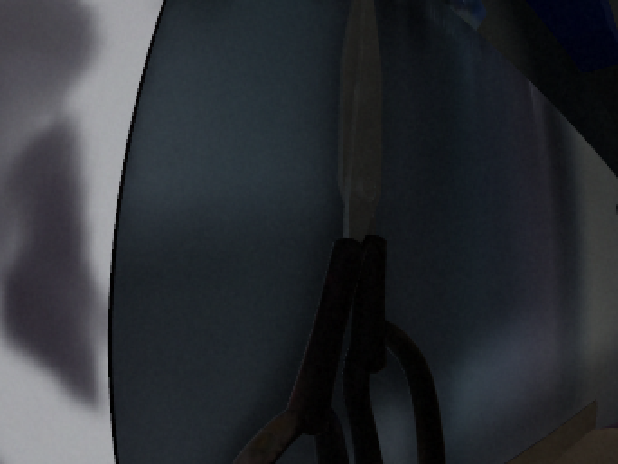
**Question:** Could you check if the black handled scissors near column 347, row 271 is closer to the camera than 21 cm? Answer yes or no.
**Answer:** Yes

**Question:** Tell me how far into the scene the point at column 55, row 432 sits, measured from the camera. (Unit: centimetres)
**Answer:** The distance between the lens and the point at column 55, row 432 is 7.9 cm.

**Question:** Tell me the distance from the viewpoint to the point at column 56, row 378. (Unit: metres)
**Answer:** Looking through the camera, the point at column 56, row 378 is about 0.081 m away.

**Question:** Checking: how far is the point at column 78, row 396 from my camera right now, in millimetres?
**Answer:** The z-distance from the camera to the point at column 78, row 396 is 84 mm.

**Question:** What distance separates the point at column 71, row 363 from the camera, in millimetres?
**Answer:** Measured from the camera, the point at column 71, row 363 is 84 mm away.

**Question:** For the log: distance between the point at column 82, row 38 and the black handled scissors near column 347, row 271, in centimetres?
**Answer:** The distance of the point at column 82, row 38 from the black handled scissors near column 347, row 271 is about 10.1 cm.

